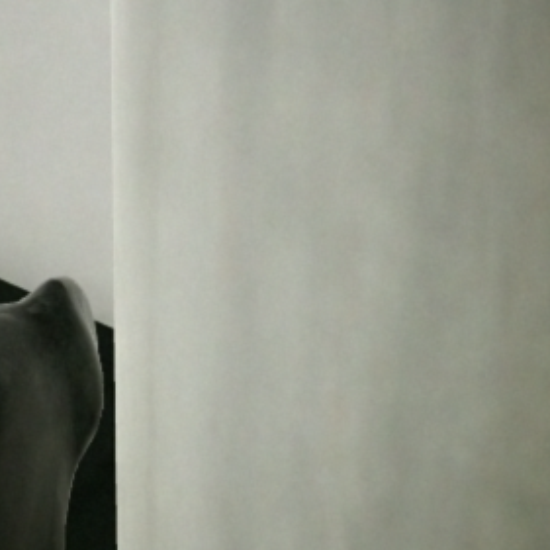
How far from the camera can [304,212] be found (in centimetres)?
2.3

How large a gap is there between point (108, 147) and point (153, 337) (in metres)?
0.434

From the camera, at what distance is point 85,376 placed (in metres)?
0.095

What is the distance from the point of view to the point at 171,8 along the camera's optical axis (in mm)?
24

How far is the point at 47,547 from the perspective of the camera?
0.277 feet

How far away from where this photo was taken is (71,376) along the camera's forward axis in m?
0.092

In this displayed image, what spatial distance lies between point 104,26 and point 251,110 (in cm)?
42.1

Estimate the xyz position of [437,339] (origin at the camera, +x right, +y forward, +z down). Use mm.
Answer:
(3, 22, 1)

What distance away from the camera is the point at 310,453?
0.025m

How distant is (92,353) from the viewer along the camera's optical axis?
3.81 inches

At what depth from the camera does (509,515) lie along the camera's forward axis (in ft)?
0.075

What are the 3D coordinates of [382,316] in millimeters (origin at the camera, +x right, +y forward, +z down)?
(2, 22, 1)

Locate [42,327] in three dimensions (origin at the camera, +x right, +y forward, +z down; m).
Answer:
(-0.018, 0.090, 0.004)

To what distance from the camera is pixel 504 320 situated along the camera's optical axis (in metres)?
0.021

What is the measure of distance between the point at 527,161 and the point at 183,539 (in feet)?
0.053
